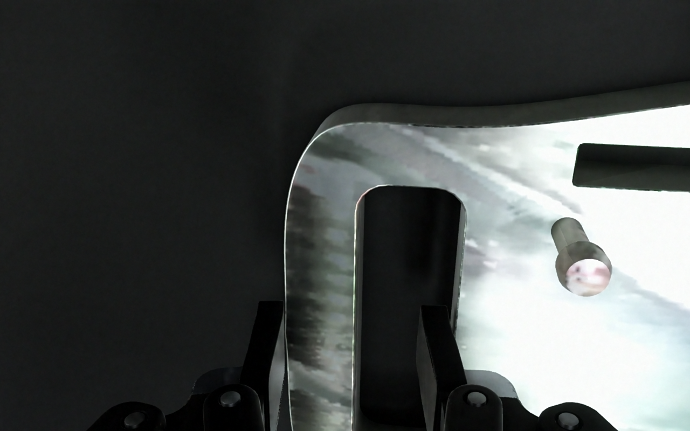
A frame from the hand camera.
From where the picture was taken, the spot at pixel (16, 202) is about 201 millimeters away.
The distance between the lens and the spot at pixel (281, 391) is 170 millimeters.
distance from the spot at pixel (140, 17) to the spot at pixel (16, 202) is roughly 76 millimeters
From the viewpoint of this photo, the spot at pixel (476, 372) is 150 millimeters away.
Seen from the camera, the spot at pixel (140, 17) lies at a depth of 171 millimeters.
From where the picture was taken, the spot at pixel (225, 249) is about 197 millimeters away.
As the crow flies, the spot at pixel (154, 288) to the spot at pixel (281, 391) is 63 millimeters.
